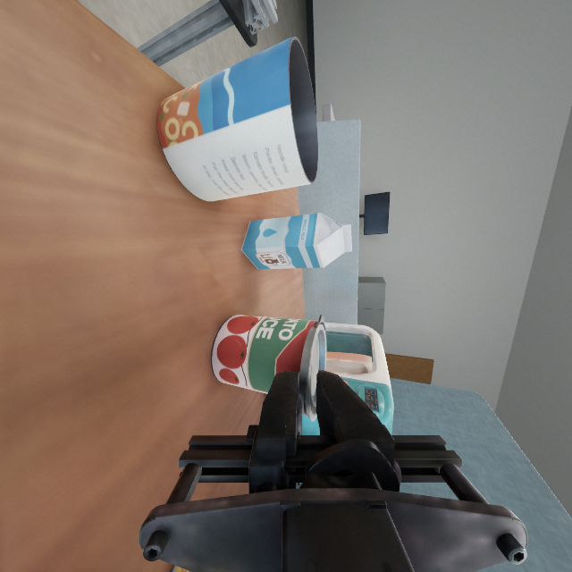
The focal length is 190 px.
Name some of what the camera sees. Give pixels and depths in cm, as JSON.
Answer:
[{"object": "noodle soup can", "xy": [231, 121], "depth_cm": 9.4}]

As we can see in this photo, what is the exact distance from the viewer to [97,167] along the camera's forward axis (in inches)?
3.38

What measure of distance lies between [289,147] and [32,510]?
0.180 metres

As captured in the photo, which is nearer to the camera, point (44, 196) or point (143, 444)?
point (44, 196)

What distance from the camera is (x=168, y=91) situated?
4.58 inches

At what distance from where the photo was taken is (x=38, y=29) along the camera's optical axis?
7.0 cm

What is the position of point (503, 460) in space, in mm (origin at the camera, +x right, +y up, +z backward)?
(281, -226, -247)

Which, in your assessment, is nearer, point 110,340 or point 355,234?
point 110,340

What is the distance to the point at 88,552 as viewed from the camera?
85mm

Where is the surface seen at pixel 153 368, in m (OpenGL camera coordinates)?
(-0.077, -0.048, -0.111)

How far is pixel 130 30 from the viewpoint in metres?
0.682

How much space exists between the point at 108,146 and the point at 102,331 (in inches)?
3.40

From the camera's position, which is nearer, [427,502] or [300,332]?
[427,502]

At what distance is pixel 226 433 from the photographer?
175 mm

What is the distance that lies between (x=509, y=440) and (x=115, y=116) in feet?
1.730

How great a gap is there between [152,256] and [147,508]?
144 mm

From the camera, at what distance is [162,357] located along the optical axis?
0.380 ft

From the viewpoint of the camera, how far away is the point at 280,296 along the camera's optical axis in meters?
0.288
